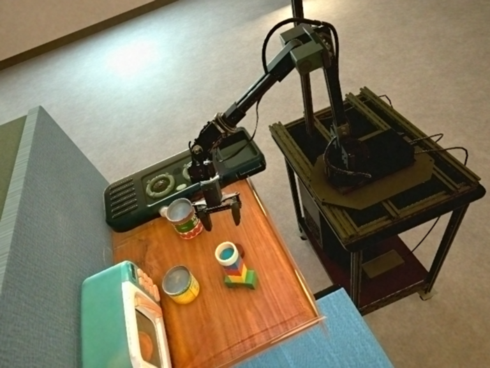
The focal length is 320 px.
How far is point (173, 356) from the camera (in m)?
0.64
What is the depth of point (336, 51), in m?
0.55
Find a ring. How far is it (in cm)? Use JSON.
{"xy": [228, 262], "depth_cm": 59.8}
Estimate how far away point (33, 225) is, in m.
0.58
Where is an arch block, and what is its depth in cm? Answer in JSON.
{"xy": [250, 278], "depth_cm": 67.5}
